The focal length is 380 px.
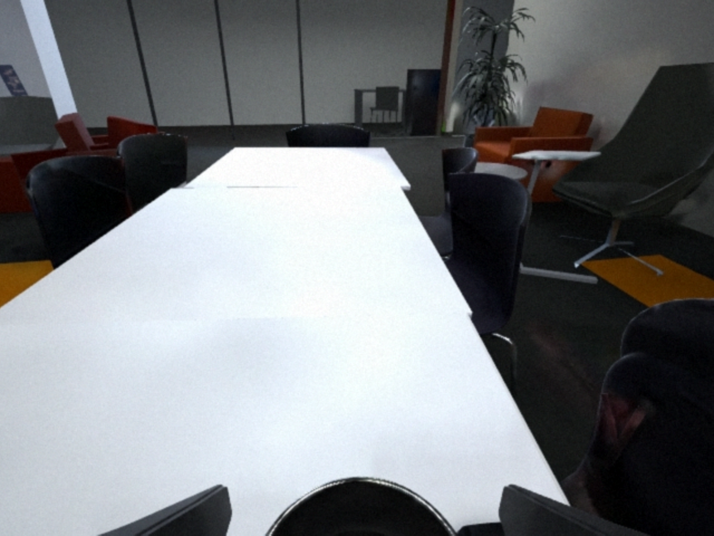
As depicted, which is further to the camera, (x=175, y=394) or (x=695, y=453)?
(x=175, y=394)

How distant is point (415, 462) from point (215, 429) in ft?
0.70

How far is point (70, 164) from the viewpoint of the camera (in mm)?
1305

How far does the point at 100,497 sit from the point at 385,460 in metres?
0.26

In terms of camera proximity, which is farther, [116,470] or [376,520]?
[116,470]

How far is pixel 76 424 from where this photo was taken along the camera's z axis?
415 mm

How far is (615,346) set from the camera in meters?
1.69

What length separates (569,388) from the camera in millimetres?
1464

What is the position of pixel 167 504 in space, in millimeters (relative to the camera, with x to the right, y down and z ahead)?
(-168, 210, 340)

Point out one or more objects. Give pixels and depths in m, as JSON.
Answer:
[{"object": "chair", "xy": [501, 199], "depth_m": 1.100}]

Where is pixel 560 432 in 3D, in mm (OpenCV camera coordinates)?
(679, 549, 1282)

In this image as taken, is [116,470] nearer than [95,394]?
Yes

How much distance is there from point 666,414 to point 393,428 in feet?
0.79

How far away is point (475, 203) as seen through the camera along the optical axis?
1.21 metres

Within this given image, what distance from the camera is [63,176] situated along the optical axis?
1274mm

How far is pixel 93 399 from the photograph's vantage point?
0.45 metres

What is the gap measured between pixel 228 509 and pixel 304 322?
1.595 ft

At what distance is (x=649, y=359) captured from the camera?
0.35m
